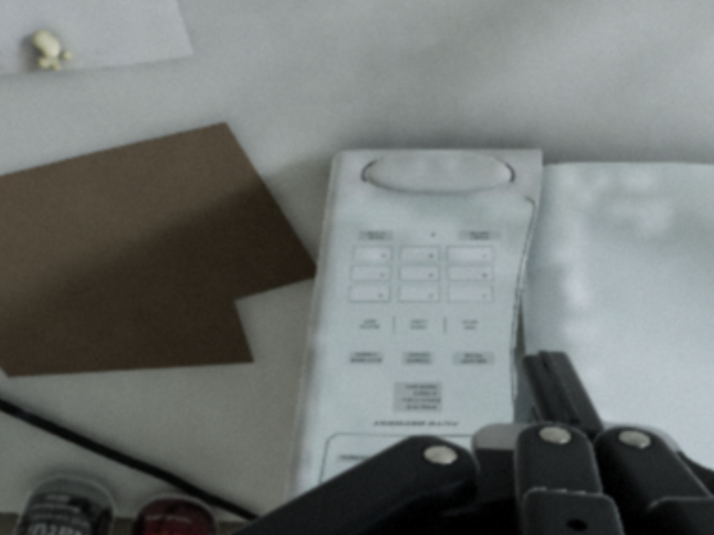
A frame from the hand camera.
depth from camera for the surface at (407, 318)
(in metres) Approximately 0.304m.
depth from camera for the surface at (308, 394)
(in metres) Approximately 0.280m.
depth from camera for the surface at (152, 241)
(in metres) Approximately 0.457m.
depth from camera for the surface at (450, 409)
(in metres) Approximately 0.269m.
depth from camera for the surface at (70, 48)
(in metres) Approximately 0.384m.
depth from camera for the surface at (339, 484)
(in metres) Approximately 0.111m.
